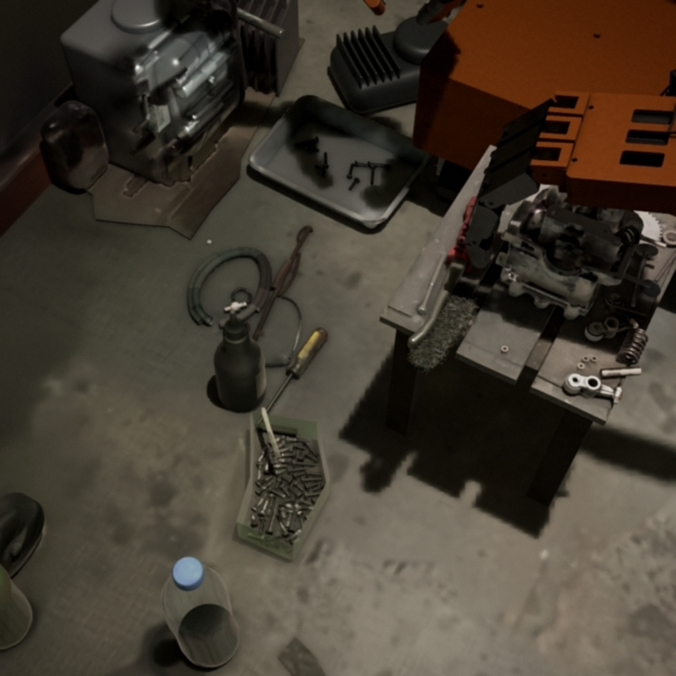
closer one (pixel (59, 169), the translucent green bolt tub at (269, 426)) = the translucent green bolt tub at (269, 426)
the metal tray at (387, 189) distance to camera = 1.59 m
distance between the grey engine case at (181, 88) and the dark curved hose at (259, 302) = 0.34 m
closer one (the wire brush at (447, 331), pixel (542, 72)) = the wire brush at (447, 331)
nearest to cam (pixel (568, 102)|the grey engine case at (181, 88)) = pixel (568, 102)
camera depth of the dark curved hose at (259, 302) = 1.45 m
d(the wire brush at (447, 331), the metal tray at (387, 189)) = 0.61 m
